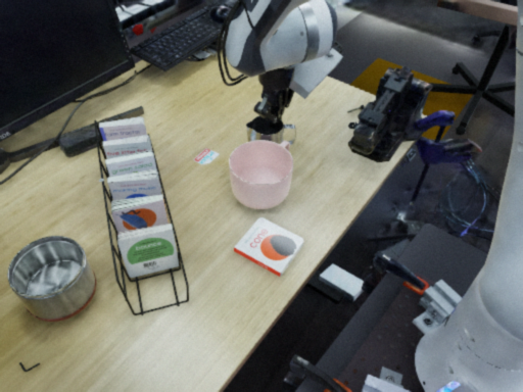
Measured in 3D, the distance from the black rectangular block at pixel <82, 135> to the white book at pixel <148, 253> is 39.5 cm.
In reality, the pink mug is 11.7 cm wide.
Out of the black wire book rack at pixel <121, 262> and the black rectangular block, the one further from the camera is the black rectangular block.
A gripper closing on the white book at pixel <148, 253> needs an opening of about 8.9 cm.
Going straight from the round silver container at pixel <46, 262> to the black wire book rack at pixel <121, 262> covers 14.3 cm.
